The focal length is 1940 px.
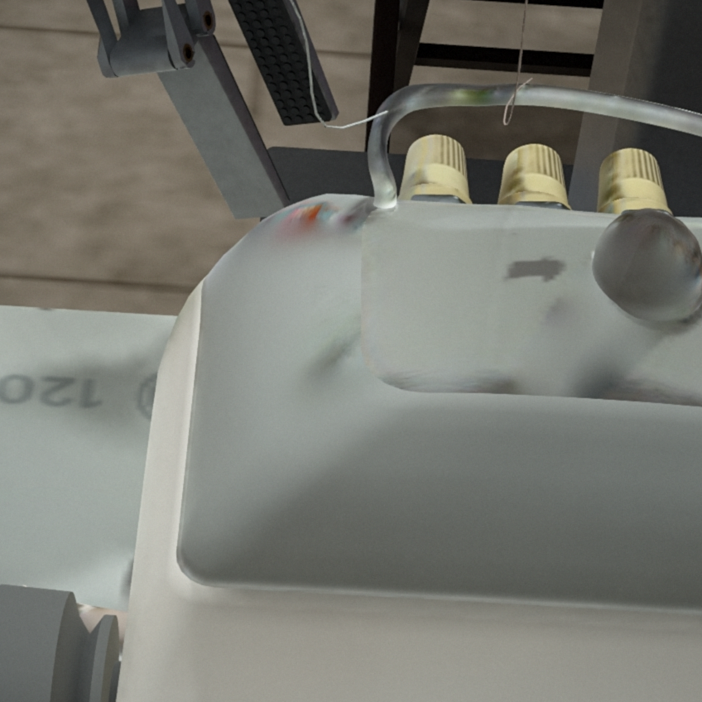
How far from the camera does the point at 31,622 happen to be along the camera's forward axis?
563 mm

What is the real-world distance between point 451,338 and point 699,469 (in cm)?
6.9

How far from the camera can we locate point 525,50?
1936mm

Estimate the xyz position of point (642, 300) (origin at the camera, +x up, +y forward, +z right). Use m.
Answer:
(0.013, 0.480, 0.072)

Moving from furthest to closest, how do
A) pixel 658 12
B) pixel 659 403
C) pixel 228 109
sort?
pixel 658 12 → pixel 228 109 → pixel 659 403

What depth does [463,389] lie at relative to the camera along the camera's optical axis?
470 millimetres

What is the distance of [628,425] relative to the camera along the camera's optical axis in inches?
18.58

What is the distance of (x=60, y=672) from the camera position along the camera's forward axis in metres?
0.558

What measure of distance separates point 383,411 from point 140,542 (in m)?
0.111

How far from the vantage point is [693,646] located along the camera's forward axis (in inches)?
19.80

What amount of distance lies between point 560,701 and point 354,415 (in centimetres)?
9.9

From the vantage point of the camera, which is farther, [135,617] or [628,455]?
[135,617]

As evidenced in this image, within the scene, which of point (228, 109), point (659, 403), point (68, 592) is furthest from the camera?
point (228, 109)

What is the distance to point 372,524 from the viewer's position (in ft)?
1.577

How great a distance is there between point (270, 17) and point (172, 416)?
8.01 inches

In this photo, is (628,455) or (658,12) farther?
(658,12)

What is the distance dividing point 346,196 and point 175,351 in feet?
0.258

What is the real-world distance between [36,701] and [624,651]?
167 millimetres

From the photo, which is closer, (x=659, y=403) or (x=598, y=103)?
(x=659, y=403)

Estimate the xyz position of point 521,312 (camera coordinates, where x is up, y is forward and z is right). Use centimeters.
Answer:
(1.0, 48.2, 4.2)

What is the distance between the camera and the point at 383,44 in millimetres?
1750

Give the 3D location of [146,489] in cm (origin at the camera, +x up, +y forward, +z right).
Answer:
(-4.0, 56.4, -5.9)

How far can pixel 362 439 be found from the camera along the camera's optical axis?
472 millimetres
